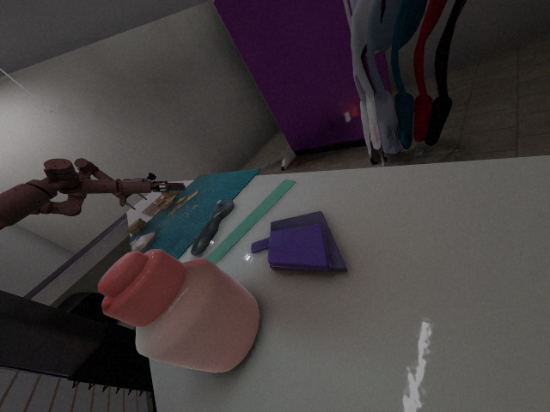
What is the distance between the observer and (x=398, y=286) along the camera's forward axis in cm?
16.3

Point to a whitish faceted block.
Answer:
(145,242)

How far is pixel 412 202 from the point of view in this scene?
0.214 meters

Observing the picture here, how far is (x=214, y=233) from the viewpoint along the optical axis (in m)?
0.415

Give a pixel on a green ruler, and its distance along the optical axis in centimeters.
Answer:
[237, 233], 36.6 centimeters

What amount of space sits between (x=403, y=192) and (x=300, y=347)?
21.8cm

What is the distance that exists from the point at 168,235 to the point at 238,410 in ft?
1.733

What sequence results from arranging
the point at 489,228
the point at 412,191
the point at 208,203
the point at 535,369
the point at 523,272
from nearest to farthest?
the point at 535,369
the point at 523,272
the point at 489,228
the point at 412,191
the point at 208,203

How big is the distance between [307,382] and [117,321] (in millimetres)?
1990

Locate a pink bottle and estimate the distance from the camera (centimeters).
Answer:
(193,335), 14.5 centimeters

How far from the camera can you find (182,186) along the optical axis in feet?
2.390

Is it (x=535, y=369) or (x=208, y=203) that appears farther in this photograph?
(x=208, y=203)

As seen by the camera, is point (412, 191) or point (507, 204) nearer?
point (507, 204)

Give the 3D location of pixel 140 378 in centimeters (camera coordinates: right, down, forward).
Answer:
(-57.1, 73.2, 75.0)

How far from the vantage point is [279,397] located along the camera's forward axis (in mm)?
151

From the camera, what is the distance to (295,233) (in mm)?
246

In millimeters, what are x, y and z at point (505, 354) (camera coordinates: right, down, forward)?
(144, 92, 110)

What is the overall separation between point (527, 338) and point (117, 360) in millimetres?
1104

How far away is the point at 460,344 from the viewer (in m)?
0.121

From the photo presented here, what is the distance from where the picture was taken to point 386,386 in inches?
4.93
